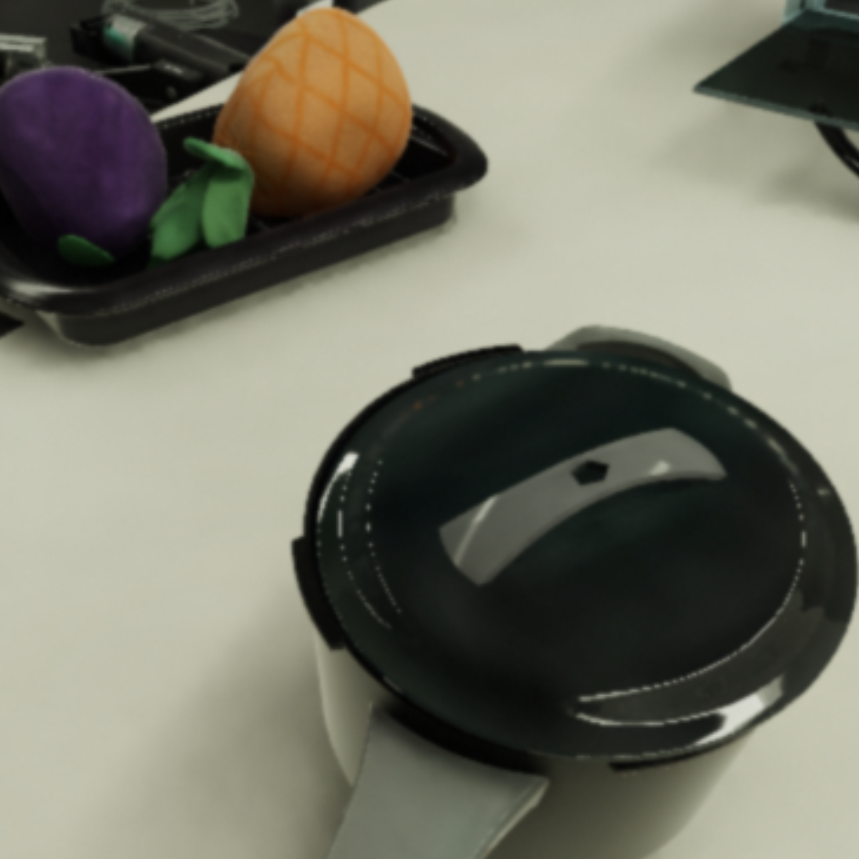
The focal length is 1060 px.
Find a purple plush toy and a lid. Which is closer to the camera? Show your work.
Purple plush toy: at (50, 175), depth ≈ 43.7 cm
Lid: at (648, 495), depth ≈ 22.2 cm
Compare the depths: 22.2 < 43.7
Closer to the camera: lid
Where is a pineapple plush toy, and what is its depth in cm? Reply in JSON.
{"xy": [293, 147], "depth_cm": 46.8}
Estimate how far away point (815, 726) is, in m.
0.30
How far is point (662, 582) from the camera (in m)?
0.21
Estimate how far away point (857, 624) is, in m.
0.33
